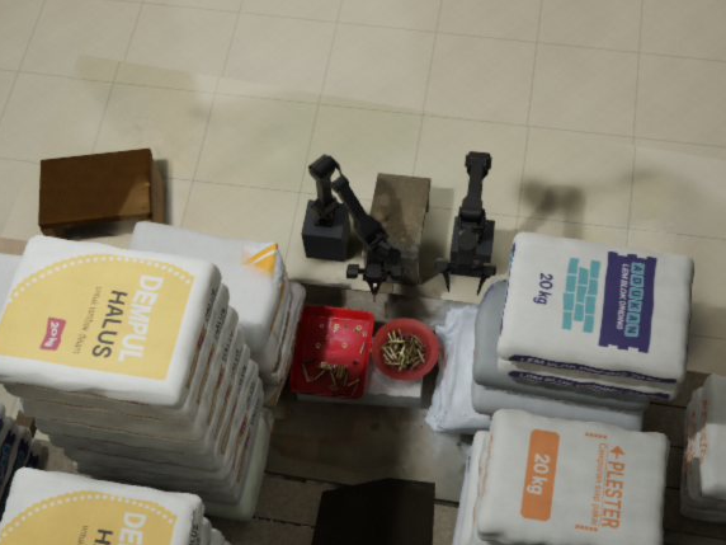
**Question:** how far away is the spot at (93, 8) from the camera in this shot
a) 940 centimetres
b) 464 centimetres
c) 229 centimetres
d) 1905 centimetres
**Answer:** b

**Question:** what depth is the red tray at pixel (326, 314) at
a) 222 centimetres
b) 373 centimetres
**Answer:** b

**Question:** Let me check the distance from the red plate at pixel (424, 333) to the red tray at pixel (326, 314).
a) 325 centimetres
b) 33 centimetres
c) 71 centimetres
d) 152 centimetres
**Answer:** b

